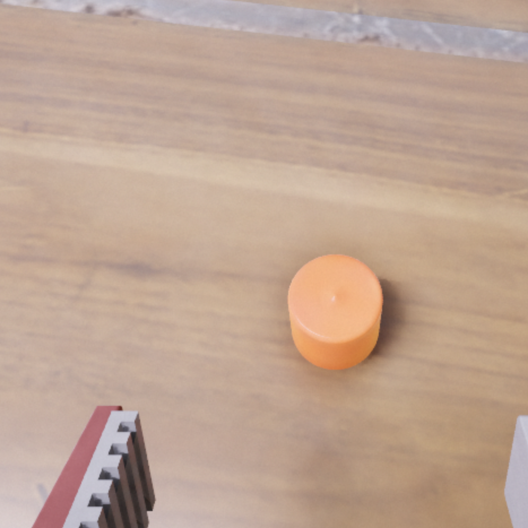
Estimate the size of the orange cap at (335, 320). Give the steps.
Real size ≈ 3.5 cm
Opposite edges: (335, 254), (335, 369)
Size in pixels = 369 − 254 = 115 px
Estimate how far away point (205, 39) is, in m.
0.262
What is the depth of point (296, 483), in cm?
17.2
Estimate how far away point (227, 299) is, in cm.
20.1
